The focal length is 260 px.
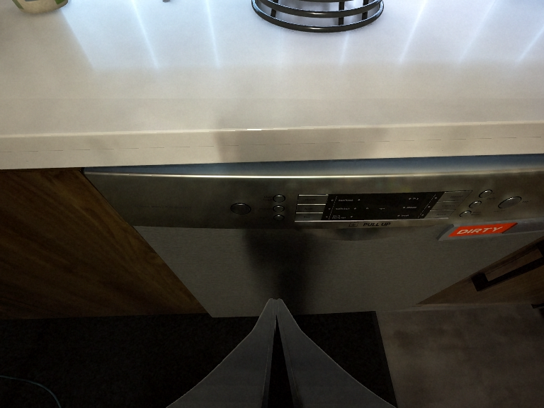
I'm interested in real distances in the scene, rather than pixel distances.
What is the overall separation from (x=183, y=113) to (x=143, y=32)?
0.165 m

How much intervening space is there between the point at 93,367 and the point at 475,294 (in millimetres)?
1190

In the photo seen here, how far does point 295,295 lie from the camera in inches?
23.15

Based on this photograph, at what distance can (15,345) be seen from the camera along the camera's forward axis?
88.1 centimetres

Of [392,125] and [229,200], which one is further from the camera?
[229,200]

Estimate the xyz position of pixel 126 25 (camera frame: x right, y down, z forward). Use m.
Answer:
(-0.173, -0.213, 0.311)

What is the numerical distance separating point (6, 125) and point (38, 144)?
0.029 metres

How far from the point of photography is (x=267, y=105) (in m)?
0.224

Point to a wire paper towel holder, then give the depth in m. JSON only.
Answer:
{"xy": [291, 26], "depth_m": 0.298}

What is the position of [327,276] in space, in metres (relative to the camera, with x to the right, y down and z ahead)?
(0.103, 0.135, 0.484)

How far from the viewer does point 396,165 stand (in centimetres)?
24.8

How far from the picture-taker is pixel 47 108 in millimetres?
221

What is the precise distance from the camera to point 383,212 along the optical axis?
292 mm

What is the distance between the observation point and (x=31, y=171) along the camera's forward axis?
258 millimetres

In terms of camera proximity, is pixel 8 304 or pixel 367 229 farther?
pixel 8 304

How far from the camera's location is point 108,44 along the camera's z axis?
0.930ft

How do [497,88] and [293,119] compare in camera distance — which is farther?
[497,88]

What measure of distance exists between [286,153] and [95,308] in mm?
768
